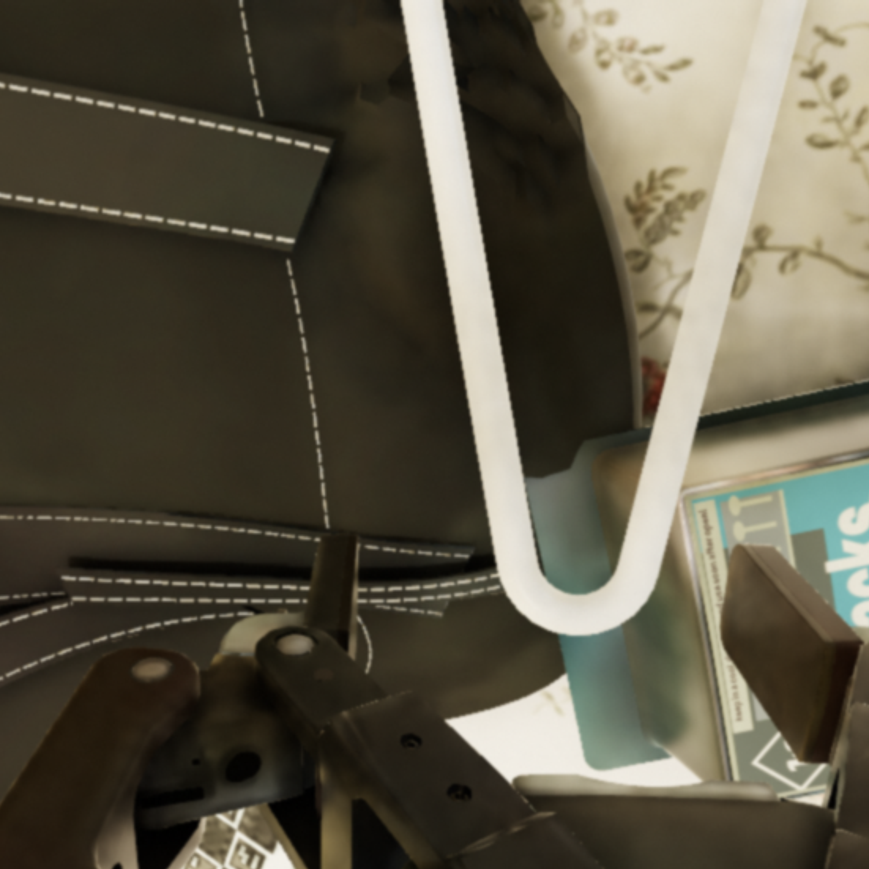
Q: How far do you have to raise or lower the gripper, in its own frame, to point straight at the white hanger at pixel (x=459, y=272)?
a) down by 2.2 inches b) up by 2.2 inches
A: b) up by 2.2 inches
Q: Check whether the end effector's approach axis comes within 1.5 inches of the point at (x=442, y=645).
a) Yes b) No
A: b) No
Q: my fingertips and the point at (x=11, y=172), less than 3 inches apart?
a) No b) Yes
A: a) No
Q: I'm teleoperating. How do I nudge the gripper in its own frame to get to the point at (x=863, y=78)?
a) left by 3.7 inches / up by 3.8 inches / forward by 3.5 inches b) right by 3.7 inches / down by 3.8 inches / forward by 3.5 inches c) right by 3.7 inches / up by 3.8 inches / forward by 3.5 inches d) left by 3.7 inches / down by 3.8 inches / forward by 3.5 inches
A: c) right by 3.7 inches / up by 3.8 inches / forward by 3.5 inches
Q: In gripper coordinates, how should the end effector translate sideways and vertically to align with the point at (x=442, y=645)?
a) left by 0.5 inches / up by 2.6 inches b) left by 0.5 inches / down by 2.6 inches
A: b) left by 0.5 inches / down by 2.6 inches
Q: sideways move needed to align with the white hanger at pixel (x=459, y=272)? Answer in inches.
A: left by 0.6 inches
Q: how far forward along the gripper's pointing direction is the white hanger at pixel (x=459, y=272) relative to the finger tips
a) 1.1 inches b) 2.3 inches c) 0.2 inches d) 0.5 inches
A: a) 1.1 inches
